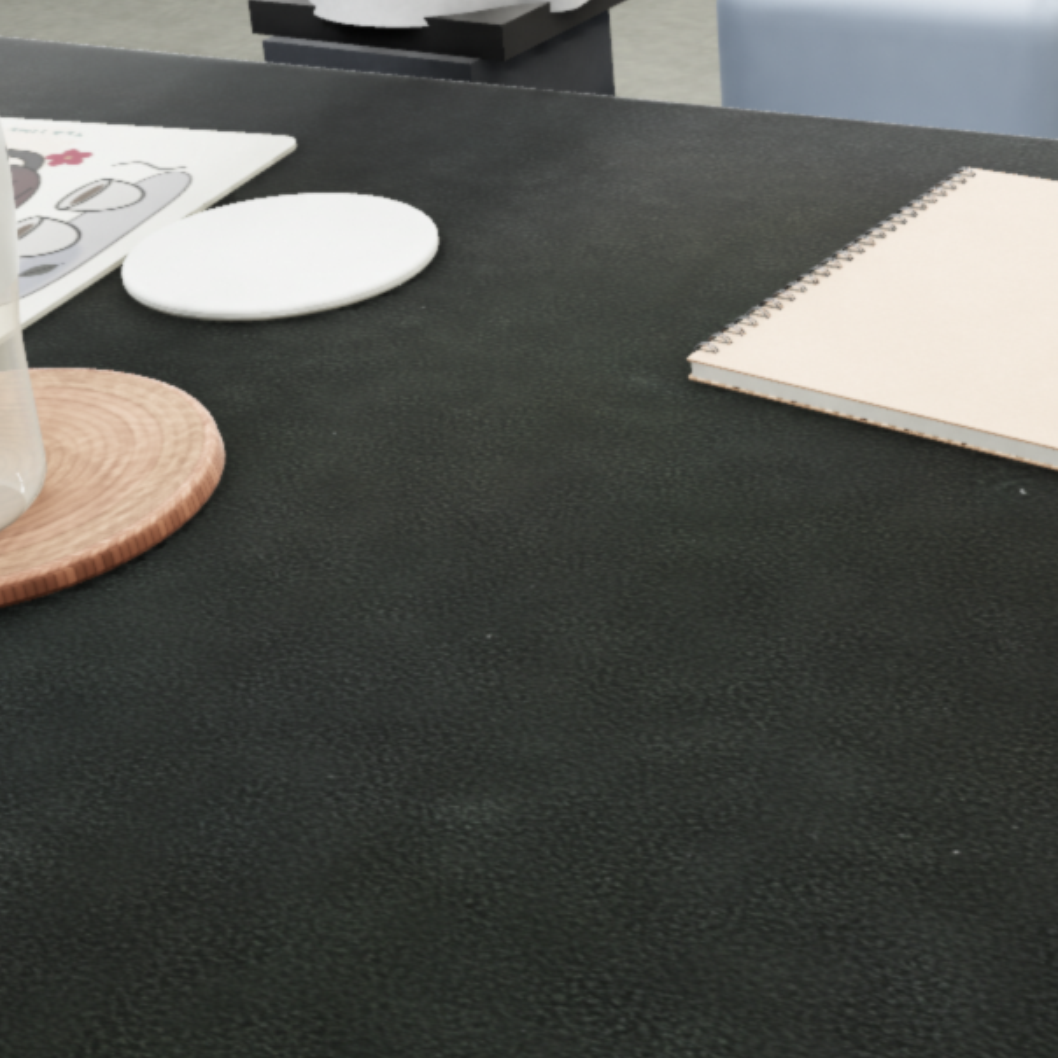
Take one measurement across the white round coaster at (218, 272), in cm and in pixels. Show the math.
True size ~ 12.4 cm
Edges: (123, 274), (437, 239)
Size in pixels = sqrt((437 - 123)**2 + (274 - 239)**2) = 316 px
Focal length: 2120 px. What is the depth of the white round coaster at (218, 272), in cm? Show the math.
Depth = focal length * true size / size in pixels = 2120 * 12.4 / 316 = 83.2 cm
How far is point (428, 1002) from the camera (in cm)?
44.9
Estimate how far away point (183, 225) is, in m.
0.883
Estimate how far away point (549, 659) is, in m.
0.571
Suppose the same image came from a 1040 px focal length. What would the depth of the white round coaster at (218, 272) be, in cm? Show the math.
Depth = focal length * true size / size in pixels = 1040 * 12.4 / 316 = 40.8 cm
